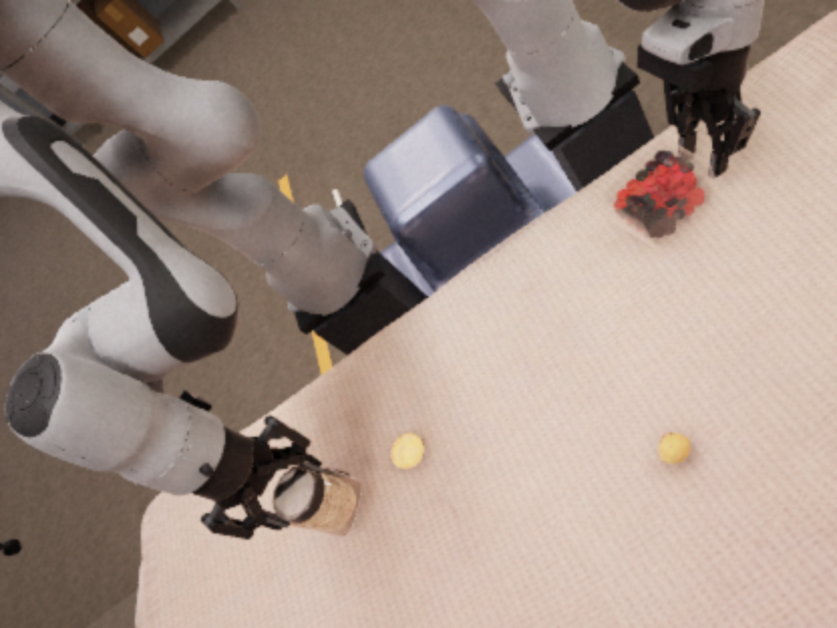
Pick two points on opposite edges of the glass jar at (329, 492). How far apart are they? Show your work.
Actual size ≈ 7.7 cm
Edges: (319, 533), (335, 469)
Apparent size = √((335 − 319)² + (533 − 469)²) = 66 px
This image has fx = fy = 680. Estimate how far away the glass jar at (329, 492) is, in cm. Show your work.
Depth = focal length × actual size ÷ apparent size = 680 × 7.7 ÷ 66 = 79.3 cm
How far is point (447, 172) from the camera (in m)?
1.109
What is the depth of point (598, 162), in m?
1.107
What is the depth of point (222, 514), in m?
0.748
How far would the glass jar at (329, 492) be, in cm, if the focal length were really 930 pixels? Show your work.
Depth = focal length × actual size ÷ apparent size = 930 × 7.7 ÷ 66 = 108.5 cm
